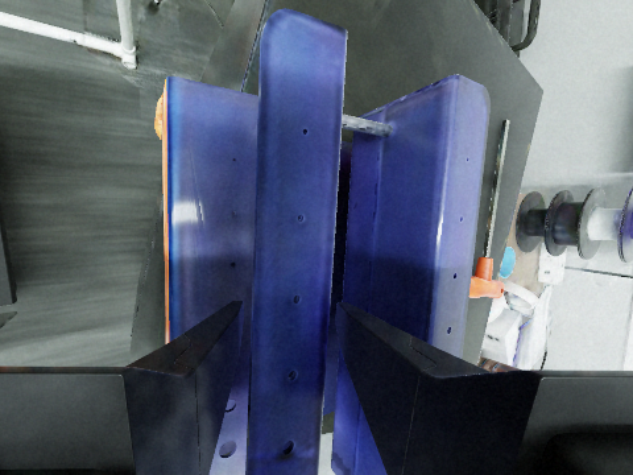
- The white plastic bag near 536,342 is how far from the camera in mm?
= 856
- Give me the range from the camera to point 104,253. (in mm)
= 822
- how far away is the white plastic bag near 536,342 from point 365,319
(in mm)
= 1007
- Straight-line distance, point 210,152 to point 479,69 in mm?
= 268
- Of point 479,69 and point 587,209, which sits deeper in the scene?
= point 587,209
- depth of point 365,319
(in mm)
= 88
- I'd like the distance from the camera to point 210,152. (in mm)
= 96
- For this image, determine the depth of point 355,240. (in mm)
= 132
